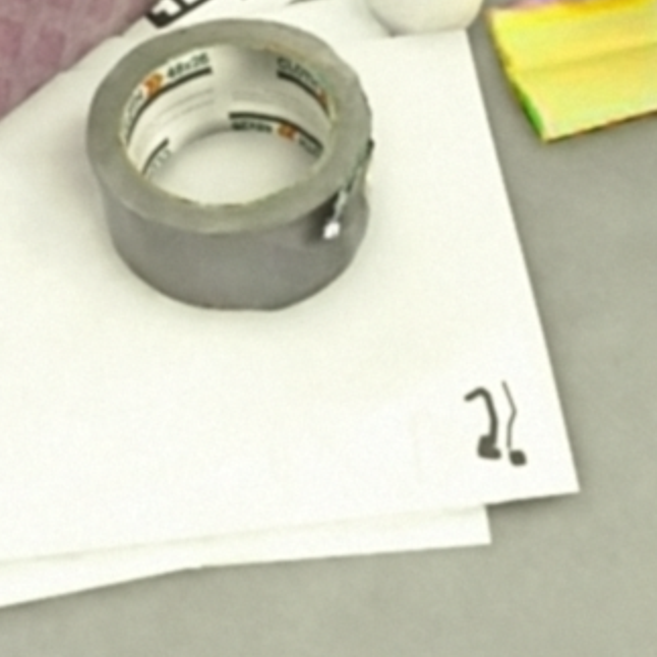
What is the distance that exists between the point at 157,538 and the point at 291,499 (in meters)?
0.047

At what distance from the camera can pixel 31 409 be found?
1.523 ft

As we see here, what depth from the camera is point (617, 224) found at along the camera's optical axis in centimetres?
50.7

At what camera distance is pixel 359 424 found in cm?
45.6

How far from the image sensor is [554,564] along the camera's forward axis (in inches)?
17.01

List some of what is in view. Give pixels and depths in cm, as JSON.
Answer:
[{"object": "yellow sticky notes", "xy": [560, 76], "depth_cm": 54.3}, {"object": "grey duct tape roll", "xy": [334, 204], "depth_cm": 44.8}]

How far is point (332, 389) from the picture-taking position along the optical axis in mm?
464

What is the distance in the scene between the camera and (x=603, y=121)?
20.75 inches

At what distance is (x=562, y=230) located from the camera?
506mm

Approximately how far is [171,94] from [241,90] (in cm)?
2.8

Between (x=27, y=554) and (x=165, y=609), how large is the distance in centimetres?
5.0

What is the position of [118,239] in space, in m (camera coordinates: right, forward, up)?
(-0.077, 0.482, 0.033)

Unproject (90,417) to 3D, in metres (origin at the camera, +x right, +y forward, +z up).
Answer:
(-0.084, 0.462, -0.032)

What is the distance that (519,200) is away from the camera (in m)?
0.515
